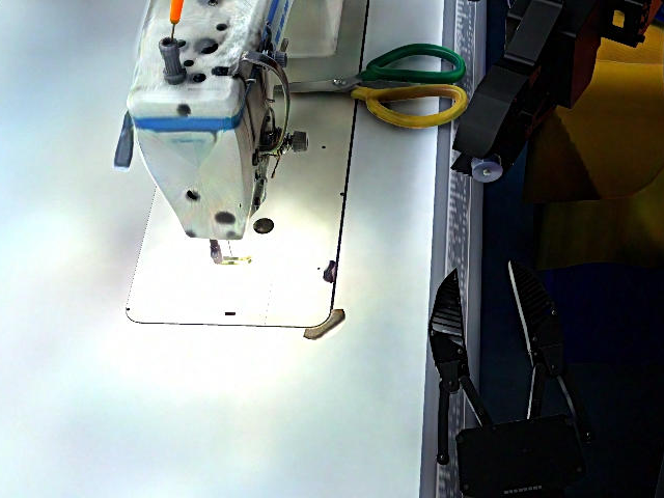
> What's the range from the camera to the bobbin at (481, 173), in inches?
33.6 in
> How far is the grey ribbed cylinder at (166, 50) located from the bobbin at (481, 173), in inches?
9.8 in
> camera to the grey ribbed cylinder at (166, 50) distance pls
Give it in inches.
36.1 in
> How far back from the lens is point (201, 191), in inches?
39.4 in
